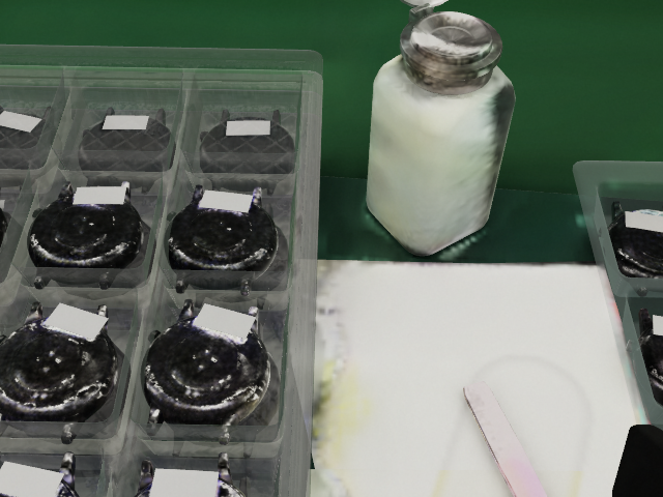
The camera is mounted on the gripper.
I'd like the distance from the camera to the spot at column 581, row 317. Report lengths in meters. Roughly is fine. 0.36 metres
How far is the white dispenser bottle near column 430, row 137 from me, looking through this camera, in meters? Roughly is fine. 0.33 metres
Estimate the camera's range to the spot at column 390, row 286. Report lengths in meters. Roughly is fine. 0.37 metres
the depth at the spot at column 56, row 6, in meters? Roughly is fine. 0.52 metres
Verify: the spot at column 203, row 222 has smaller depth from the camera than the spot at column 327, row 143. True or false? True
